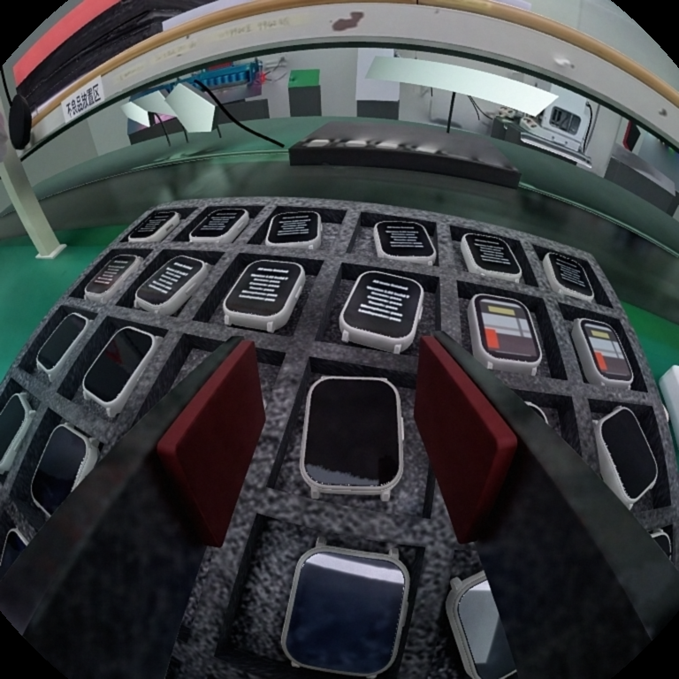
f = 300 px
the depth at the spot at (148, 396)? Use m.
about 0.118 meters
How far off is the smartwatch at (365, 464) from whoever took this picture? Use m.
about 0.100 meters
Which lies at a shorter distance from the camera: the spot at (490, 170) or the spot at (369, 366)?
the spot at (369, 366)
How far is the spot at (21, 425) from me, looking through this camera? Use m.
about 0.099 meters
